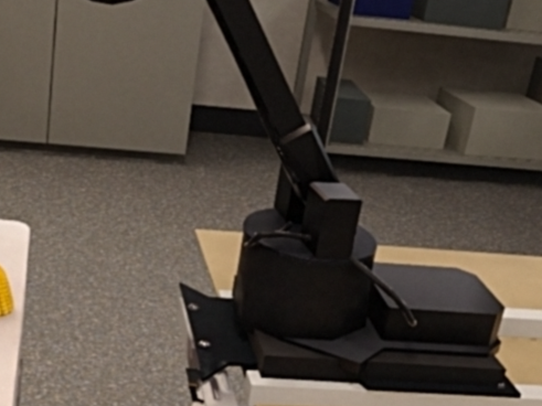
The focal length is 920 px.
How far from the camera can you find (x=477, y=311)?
0.711 m

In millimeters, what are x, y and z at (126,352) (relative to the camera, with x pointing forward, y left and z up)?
(1807, 288, -299)

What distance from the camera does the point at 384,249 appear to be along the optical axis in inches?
39.65

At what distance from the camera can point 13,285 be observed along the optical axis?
75.8 centimetres

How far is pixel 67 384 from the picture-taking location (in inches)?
65.27

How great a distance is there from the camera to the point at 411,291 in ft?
2.382

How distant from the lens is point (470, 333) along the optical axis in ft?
2.346

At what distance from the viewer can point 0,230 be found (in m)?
0.865

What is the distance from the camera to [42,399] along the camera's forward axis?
1.595 meters

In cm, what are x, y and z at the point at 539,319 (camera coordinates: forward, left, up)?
(84.7, -23.5, -10.4)

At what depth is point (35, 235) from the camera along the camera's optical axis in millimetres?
2291
